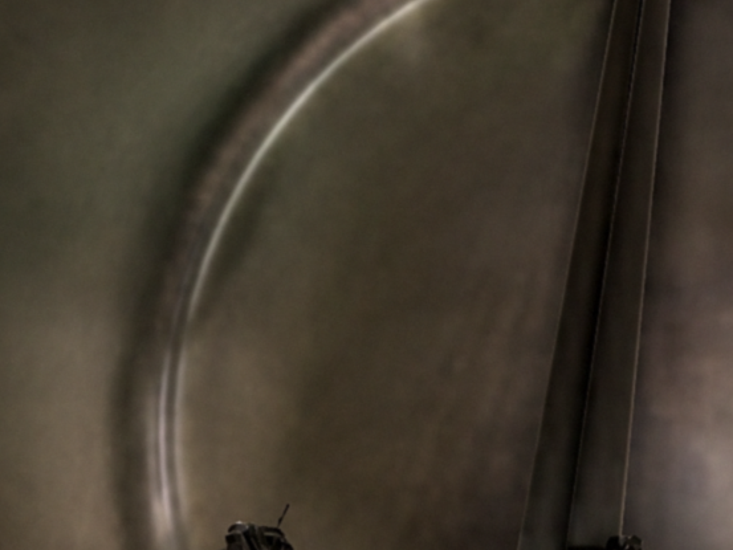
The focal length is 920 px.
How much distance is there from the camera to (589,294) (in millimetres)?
111

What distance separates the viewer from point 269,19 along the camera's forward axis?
158 mm

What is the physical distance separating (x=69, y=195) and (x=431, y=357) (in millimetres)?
61

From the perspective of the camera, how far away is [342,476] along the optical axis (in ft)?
0.513

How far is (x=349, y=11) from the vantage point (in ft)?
0.539

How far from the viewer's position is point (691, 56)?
0.482 feet

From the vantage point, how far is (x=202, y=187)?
0.168 m

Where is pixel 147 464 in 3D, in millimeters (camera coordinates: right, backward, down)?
(-38, -165, 33)

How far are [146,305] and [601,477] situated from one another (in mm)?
97

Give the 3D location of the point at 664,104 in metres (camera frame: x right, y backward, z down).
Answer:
(0.049, -0.147, -0.028)

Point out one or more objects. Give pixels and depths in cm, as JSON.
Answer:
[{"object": "chopstick", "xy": [601, 439], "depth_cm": 9.8}]

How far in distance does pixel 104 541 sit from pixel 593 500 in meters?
0.091

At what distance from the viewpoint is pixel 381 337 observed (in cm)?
15.8

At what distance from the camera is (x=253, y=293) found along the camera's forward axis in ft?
0.547
